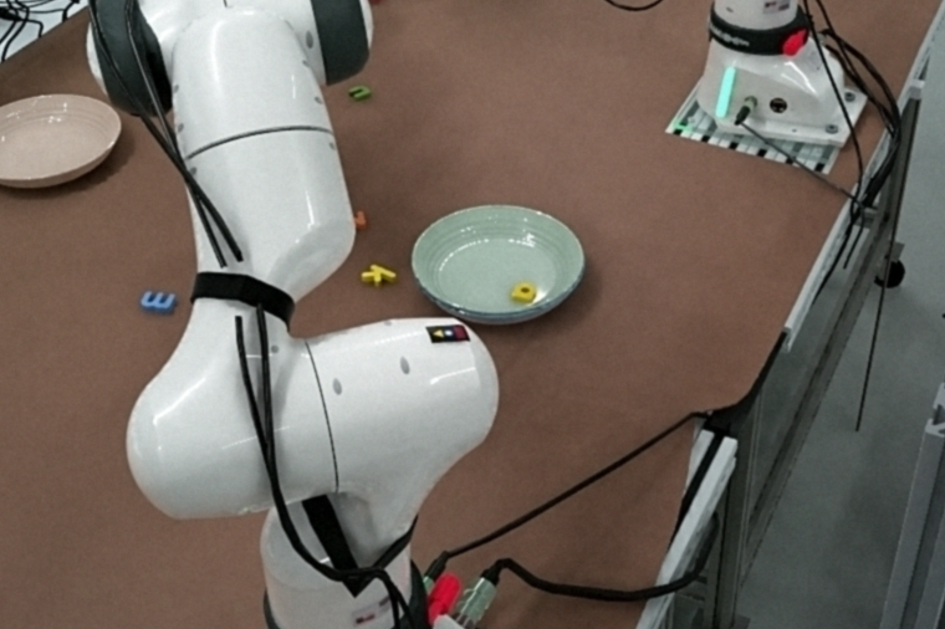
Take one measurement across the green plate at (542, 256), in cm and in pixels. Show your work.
Physical size ≈ 19.7 cm
Opposite edges: (411, 260), (582, 260)
Size in the image = 582 − 411 = 171 px
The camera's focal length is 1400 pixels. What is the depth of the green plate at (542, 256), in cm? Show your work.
Distance from the camera = focal length × physical size ÷ size in the image = 1400 × 19.7 ÷ 171 = 161.3 cm
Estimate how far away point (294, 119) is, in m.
0.98
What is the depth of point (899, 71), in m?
2.04
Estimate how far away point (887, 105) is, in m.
1.97
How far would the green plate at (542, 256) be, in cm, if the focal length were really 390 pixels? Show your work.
Distance from the camera = focal length × physical size ÷ size in the image = 390 × 19.7 ÷ 171 = 44.9 cm
